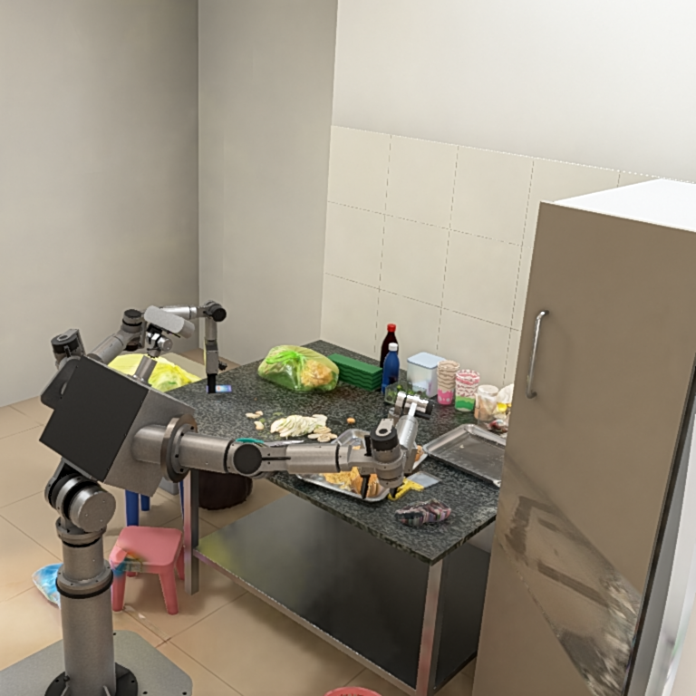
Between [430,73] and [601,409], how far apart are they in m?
1.49

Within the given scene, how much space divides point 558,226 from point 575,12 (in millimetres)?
964

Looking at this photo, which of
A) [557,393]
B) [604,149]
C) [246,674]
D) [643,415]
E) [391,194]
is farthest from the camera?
[391,194]

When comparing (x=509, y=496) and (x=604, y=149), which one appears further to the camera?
(x=604, y=149)

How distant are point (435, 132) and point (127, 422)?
162.5cm

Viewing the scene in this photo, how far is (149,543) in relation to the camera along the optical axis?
3183 millimetres

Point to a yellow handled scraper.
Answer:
(420, 478)

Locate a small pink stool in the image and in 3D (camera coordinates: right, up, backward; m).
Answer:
(155, 543), at (-0.727, -0.737, -3.185)

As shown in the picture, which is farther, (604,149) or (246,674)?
(246,674)

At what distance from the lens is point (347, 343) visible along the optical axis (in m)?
3.54

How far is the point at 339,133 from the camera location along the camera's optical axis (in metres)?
3.30

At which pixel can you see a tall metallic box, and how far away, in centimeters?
(550, 617), 228.7 centimeters

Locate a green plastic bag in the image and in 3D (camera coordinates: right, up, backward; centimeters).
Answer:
[290, 372], at (-21.2, -8.9, -311.3)

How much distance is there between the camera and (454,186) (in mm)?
3015

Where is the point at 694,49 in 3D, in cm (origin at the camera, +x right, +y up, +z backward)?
(98.3, 84.7, -239.3)

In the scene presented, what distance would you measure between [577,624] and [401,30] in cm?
206.4

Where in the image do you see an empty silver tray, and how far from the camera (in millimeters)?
(481, 463), 2669 millimeters

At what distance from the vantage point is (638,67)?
250.6cm

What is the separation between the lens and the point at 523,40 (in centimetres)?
272.1

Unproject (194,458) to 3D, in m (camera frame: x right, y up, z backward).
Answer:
(-0.358, -0.257, -1.968)

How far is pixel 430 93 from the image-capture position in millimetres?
2996

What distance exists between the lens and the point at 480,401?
9.669 feet
